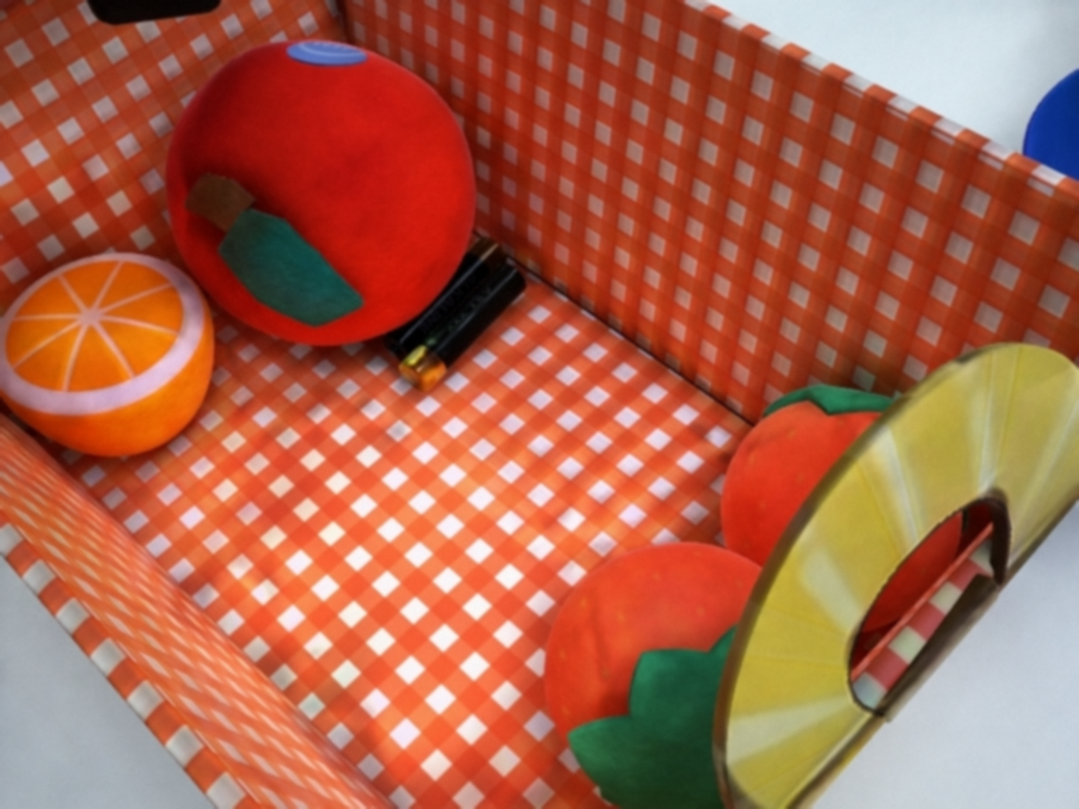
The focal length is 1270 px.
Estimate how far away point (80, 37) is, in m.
0.323
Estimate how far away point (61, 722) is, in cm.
30.2
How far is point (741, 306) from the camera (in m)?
0.304
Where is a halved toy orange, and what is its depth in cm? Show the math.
Pixel: (141, 381)
Edges: (106, 254), (106, 456)
Size in pixels = 456 − 254 = 202 px
True size ≈ 5.3 cm
Distance = focal length × true size ÷ size in pixels = 1270 × 5.3 ÷ 202 = 33.3 cm
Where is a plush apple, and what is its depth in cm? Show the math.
Pixel: (357, 225)
Edges: (165, 192), (476, 192)
Size in pixels = 476 − 165 = 311 px
True size ≈ 7.7 cm
Distance = focal length × true size ÷ size in pixels = 1270 × 7.7 ÷ 311 = 31.4 cm
